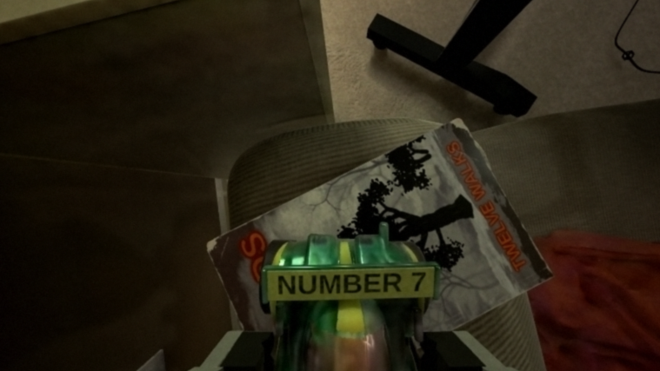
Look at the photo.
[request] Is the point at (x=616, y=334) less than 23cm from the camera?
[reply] No
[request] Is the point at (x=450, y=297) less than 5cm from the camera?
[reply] No
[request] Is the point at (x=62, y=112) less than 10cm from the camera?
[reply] No
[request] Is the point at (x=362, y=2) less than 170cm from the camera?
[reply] Yes
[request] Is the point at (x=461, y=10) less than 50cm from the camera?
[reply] No
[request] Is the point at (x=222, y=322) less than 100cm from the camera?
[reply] Yes
